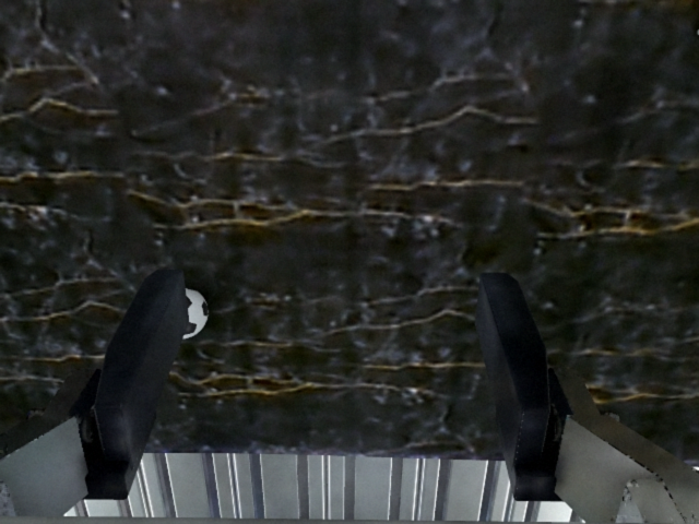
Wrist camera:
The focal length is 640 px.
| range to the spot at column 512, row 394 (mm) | 128 |
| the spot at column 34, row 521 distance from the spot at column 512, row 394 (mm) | 86 |
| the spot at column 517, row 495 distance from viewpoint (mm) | 124 |
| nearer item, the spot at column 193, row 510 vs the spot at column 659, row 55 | spot at column 659, row 55 |
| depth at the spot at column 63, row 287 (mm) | 460 |
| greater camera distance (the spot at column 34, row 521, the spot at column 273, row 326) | spot at column 273, row 326 |
